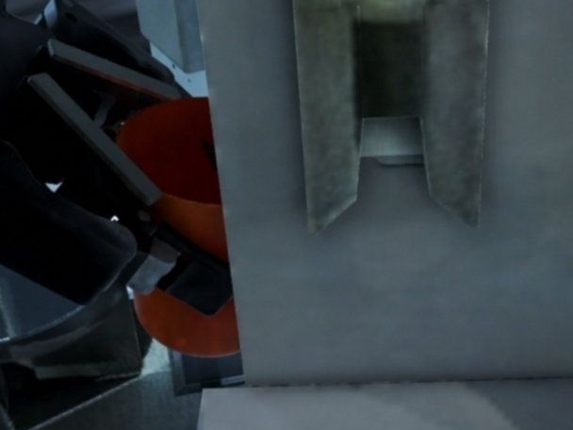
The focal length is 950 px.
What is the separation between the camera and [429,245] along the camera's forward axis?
0.892 feet

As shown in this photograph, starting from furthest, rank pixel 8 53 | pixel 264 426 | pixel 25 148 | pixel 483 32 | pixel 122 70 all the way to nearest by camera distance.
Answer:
1. pixel 122 70
2. pixel 8 53
3. pixel 25 148
4. pixel 264 426
5. pixel 483 32

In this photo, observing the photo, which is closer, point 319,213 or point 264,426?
point 319,213

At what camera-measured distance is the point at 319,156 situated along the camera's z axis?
0.775 feet

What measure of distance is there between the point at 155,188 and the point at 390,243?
0.297 ft

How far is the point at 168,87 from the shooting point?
0.379 m

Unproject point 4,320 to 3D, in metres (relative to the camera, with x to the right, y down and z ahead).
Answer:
(-0.499, 0.186, 1.684)

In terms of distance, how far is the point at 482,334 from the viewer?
0.289 m

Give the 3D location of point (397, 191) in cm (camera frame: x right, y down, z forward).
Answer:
(3.0, -0.6, 26.2)

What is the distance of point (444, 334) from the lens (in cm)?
28.9

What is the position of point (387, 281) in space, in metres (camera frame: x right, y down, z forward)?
(0.030, 0.019, 0.279)

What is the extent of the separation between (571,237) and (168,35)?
0.380 meters

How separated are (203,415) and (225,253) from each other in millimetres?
63

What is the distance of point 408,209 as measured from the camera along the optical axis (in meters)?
0.265

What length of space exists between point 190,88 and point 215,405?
1.395ft

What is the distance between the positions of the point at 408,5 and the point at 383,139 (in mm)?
45

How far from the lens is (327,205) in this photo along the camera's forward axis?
0.244 m

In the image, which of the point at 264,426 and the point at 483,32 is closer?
the point at 483,32

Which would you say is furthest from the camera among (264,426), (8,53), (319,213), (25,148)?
(8,53)

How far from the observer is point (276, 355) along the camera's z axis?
11.66 inches

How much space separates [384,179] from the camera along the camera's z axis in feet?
0.854

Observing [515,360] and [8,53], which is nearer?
[515,360]

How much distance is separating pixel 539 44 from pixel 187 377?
1.871 metres
